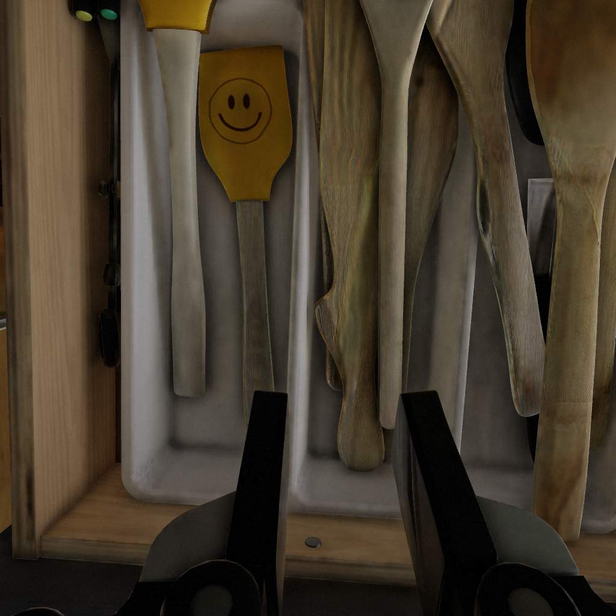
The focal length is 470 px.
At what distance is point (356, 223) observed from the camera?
0.26m

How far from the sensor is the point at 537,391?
0.27 m

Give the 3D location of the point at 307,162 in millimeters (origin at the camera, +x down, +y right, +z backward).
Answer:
(-77, 0, -251)

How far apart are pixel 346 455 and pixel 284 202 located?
164 millimetres

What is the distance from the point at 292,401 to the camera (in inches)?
10.43

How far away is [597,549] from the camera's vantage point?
251 mm

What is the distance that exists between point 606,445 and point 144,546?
259mm

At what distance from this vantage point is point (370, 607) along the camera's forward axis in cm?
22.0

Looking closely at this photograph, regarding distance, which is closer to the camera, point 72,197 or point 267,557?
point 267,557

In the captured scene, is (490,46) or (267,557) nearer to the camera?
(267,557)

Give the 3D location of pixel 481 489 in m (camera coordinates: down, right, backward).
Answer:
(0.110, 0.106, -0.287)

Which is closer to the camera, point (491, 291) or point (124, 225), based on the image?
point (124, 225)

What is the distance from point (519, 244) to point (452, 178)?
5.6 centimetres

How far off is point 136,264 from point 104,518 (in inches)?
5.53

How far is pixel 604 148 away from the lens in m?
0.21

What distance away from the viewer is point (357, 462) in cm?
29.9

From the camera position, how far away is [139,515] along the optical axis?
263mm
